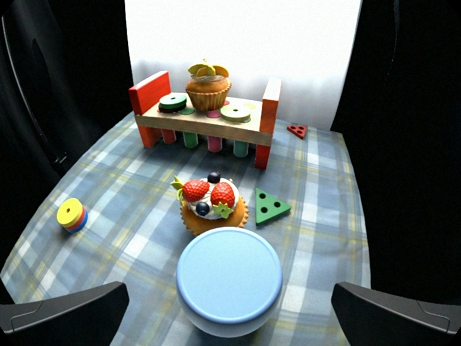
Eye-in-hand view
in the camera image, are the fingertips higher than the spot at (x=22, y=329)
Yes.

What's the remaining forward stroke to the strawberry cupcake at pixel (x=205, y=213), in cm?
10.0 cm.

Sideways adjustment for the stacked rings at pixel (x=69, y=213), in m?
0.212 m to the left.

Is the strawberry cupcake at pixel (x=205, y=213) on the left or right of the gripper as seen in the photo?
Left.

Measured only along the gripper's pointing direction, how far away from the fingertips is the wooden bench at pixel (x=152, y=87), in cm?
21.1 cm.

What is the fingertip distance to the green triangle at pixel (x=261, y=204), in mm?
172 mm.

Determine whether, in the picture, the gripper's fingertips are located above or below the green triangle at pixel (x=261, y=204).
Below.

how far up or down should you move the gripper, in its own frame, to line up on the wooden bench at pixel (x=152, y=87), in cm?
18.8 cm up.

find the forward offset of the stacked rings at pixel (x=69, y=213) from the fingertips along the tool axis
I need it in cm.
12.4 cm.

